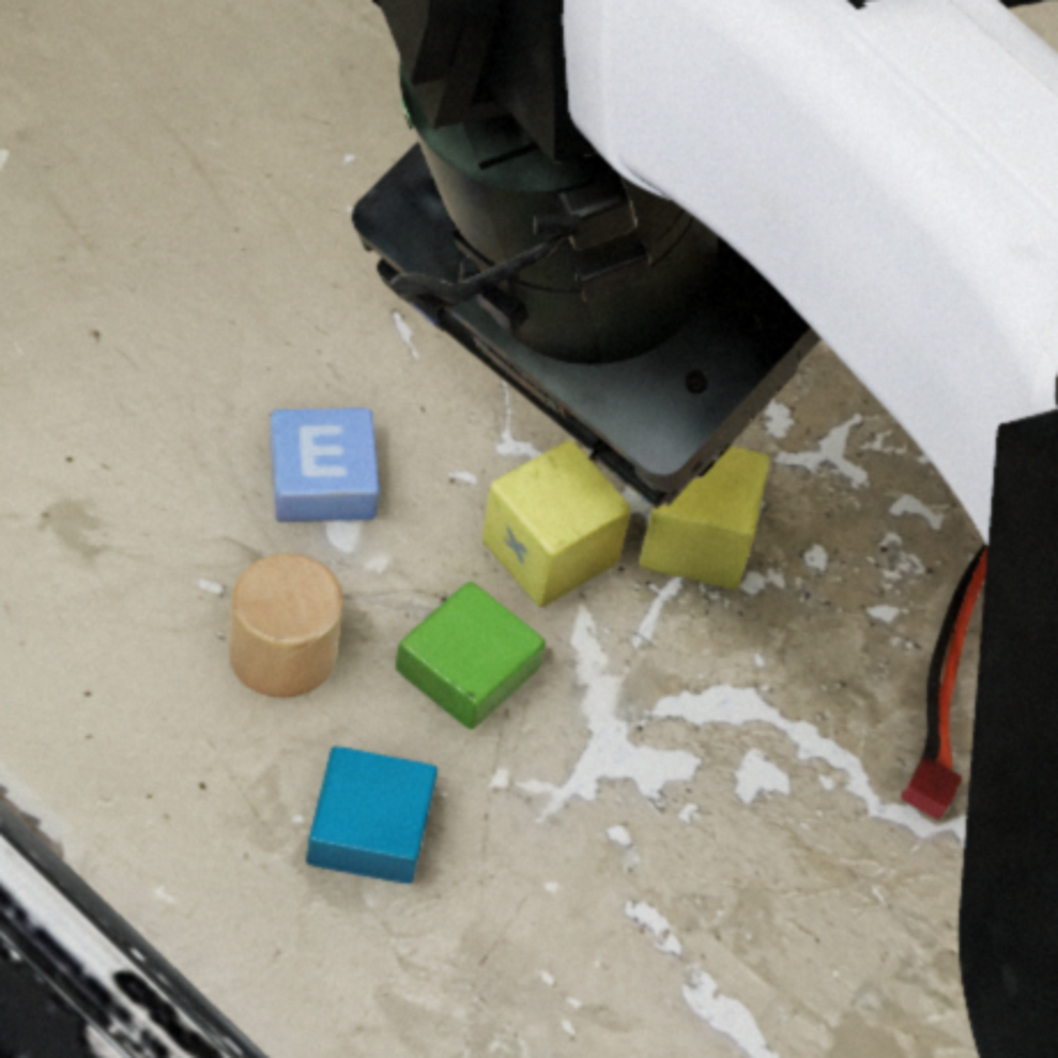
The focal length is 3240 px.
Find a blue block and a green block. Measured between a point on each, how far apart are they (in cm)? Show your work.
Blue block: pixel (355, 817), depth ≈ 85.9 cm
Green block: pixel (488, 668), depth ≈ 89.3 cm
Offset across the image ≈ 4.8 cm
Depth offset = 89.3 - 85.9 = 3.4 cm
Straight-line distance = √(offset across the image² + depth offset²) = √(4.8² + 3.4²) = 5.9 cm
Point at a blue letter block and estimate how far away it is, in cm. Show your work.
Position in the image: (327, 484)
Edge pixels: (322, 409), (326, 521)
Span in pixels = √((326 - 322)² + (521 - 409)²) = 112 px
True span ≈ 3.3 cm
Depth = focal length × true span / span in pixels = 3240 × 3.3 / 112 = 95.5 cm
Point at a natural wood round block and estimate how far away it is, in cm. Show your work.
Position in the image: (295, 631)
Edge pixels: (280, 696), (290, 554)
Span in pixels = √((290 - 280)² + (696 - 554)²) = 142 px
True span ≈ 4.0 cm
Depth = focal length × true span / span in pixels = 3240 × 4.0 / 142 = 91.3 cm
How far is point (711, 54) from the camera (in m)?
0.544
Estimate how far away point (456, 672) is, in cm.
89.0
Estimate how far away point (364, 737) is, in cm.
89.0
